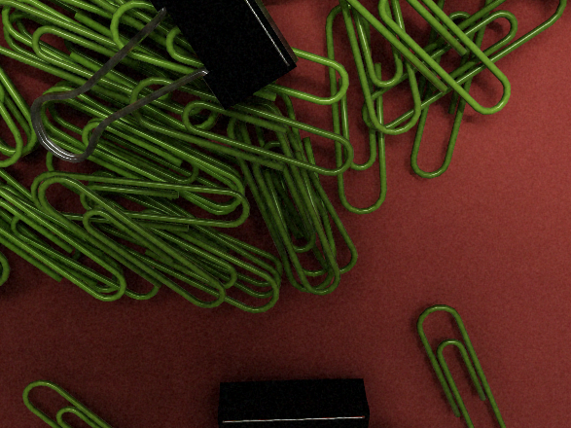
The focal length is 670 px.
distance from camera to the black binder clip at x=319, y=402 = 4.4 inches.
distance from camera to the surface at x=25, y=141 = 3.9 inches.
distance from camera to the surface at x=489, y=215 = 4.2 inches.
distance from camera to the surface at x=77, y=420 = 4.7 inches.
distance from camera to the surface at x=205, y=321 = 4.4 inches.
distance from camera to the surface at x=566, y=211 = 4.2 inches.
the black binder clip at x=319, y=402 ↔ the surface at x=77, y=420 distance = 1.7 inches.
